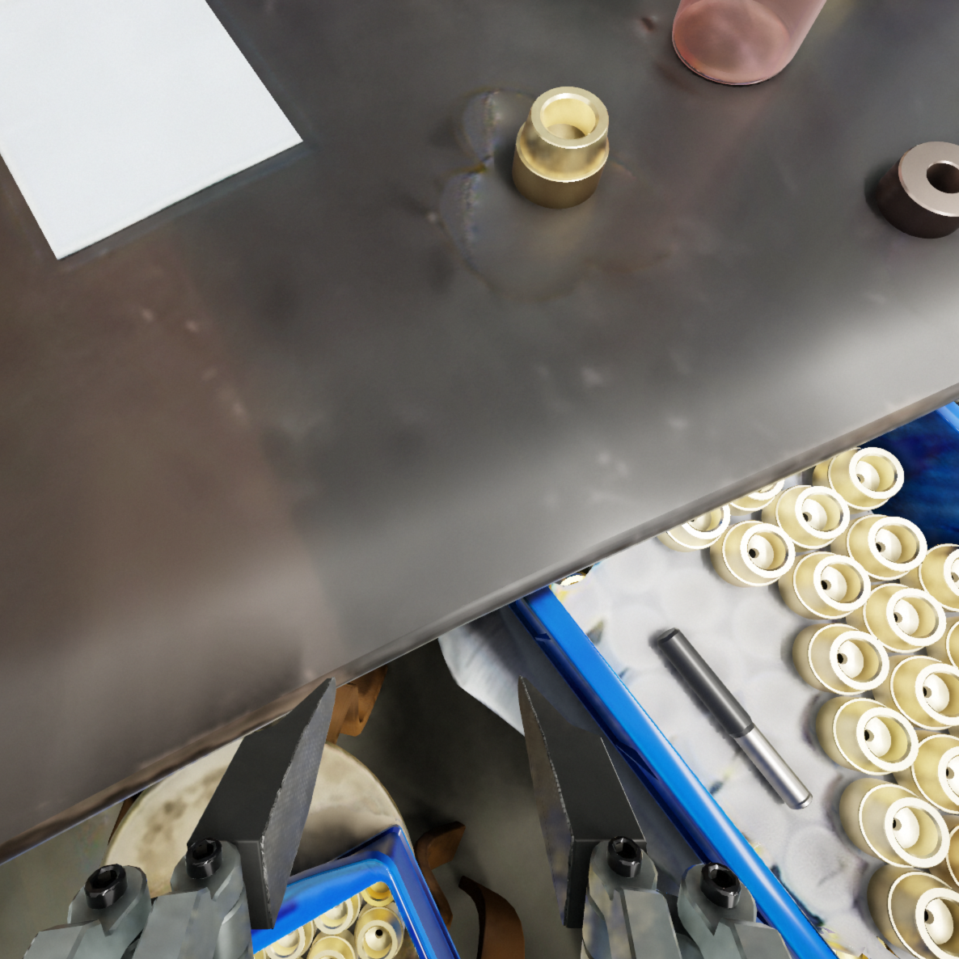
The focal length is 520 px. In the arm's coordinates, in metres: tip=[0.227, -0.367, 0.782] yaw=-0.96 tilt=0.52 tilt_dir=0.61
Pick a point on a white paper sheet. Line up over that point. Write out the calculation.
White paper sheet: at (92, 102)
Going straight down, the gripper lands at: (439, 652)
Gap right in the picture ≈ -0.163 m
Gap up in the picture ≈ 0.262 m
Picture right, in the arm's axes = (cos(yaw), sin(yaw)) = (cos(-0.96), sin(-0.96)) = (0.574, -0.819)
Picture up, in the arm's axes = (-sin(yaw), cos(yaw)) = (0.819, 0.574)
Move = gap right × picture right + gap up × picture up = -0.163 × (0.574, -0.819) + 0.262 × (0.819, 0.574) = (0.121, 0.284) m
Goal = tip + move = (0.227, -0.367) + (0.121, 0.284) = (0.348, -0.083) m
Distance to move = √(0.121² + 0.284²) = 0.309 m
Already lined up (within 0.02 m)? 0.309 ≥ 0.02, so no
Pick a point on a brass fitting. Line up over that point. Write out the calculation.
Brass fitting: at (553, 128)
Going straight down, the gripper lands at: (439, 652)
Gap right in the picture ≈ 0.053 m
Gap up in the picture ≈ 0.230 m
Picture right, in the arm's axes = (cos(yaw), sin(yaw)) = (cos(-0.96), sin(-0.96)) = (0.574, -0.819)
Picture up, in the arm's axes = (-sin(yaw), cos(yaw)) = (0.819, 0.574)
Move = gap right × picture right + gap up × picture up = 0.053 × (0.574, -0.819) + 0.230 × (0.819, 0.574) = (0.219, 0.089) m
Goal = tip + move = (0.227, -0.367) + (0.219, 0.089) = (0.446, -0.278) m
Distance to move = √(0.219² + 0.089²) = 0.236 m
Already lined up (within 0.02 m)? 0.236 ≥ 0.02, so no
